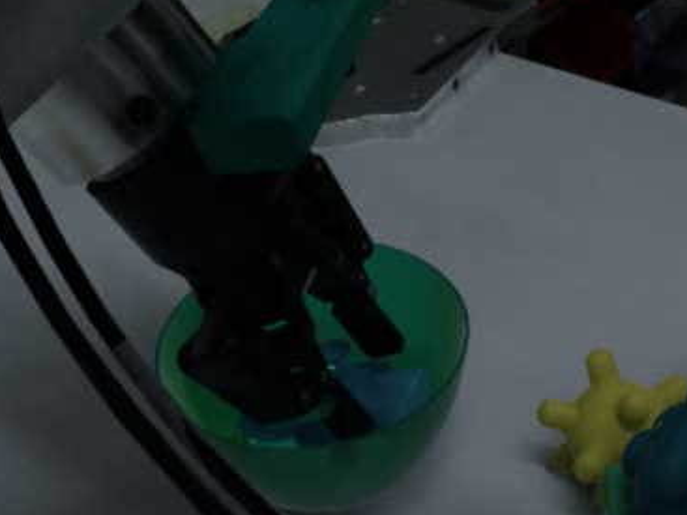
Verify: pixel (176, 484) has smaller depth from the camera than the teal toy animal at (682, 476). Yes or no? Yes
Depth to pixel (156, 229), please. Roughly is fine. 45 cm
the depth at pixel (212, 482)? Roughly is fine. 56 cm
